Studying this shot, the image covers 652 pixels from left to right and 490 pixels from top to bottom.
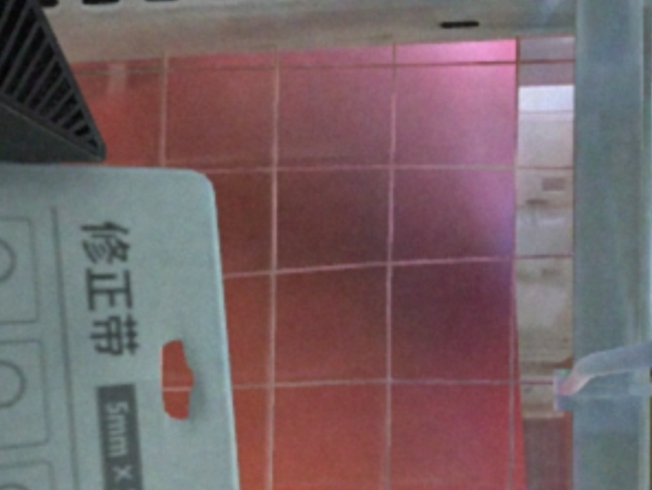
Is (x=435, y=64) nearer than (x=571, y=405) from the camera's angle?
No

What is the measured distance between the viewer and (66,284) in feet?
0.619

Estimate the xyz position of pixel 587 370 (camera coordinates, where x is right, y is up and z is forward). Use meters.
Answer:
(0.054, -0.026, 0.190)

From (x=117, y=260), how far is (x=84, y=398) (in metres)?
0.028

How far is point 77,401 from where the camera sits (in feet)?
0.611

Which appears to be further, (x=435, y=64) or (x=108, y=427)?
(x=435, y=64)

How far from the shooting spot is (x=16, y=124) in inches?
6.40

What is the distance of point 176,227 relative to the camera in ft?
0.656

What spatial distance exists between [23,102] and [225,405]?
0.073 meters

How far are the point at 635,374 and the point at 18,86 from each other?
30.1cm

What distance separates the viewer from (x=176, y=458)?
19.3 centimetres

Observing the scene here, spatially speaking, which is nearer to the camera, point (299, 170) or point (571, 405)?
point (571, 405)

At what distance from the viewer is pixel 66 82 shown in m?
0.173

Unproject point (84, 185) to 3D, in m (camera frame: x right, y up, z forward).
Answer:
(-0.047, 0.011, 0.193)

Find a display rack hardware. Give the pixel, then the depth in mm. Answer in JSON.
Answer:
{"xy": [596, 381], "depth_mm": 390}

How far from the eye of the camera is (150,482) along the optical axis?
0.190 meters

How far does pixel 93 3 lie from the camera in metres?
0.515

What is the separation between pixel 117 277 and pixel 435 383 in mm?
319
